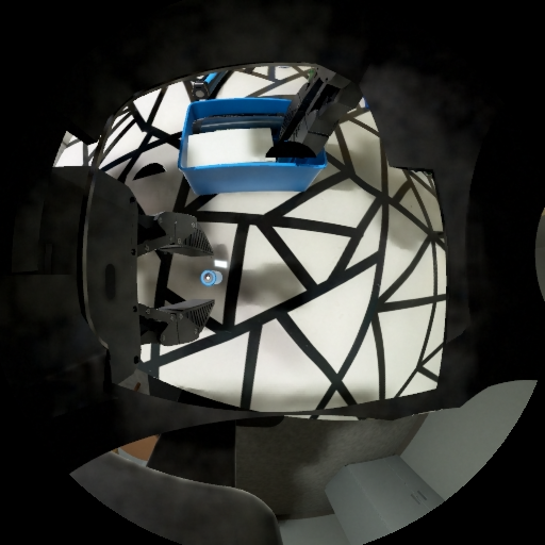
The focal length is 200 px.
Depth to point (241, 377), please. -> Roughly 0.283 meters.
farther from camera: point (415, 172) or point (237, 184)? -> Point (415, 172) is farther.
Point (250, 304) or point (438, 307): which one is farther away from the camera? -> Probably point (438, 307).
